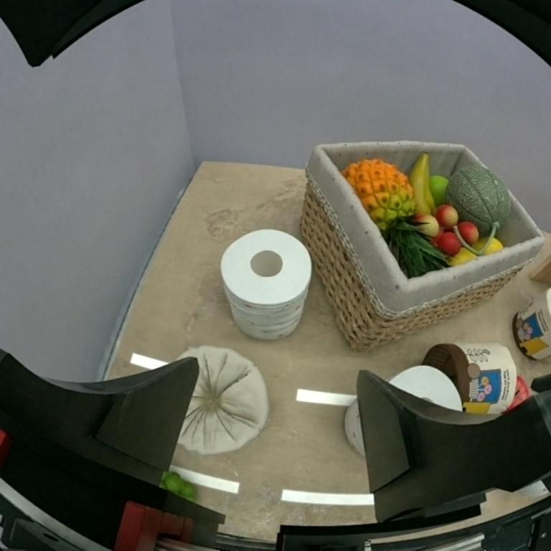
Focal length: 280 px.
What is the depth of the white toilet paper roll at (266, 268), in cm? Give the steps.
Actual span ≈ 15.3 cm
Endpoints: (266, 229), (266, 339)
Apparent span = 339 − 229 = 110 px
Depth = focal length × actual span ÷ apparent span = 280 × 15.3 ÷ 110 = 38.9 cm
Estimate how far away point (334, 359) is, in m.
0.384
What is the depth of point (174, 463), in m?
0.297
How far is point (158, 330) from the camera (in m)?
0.401
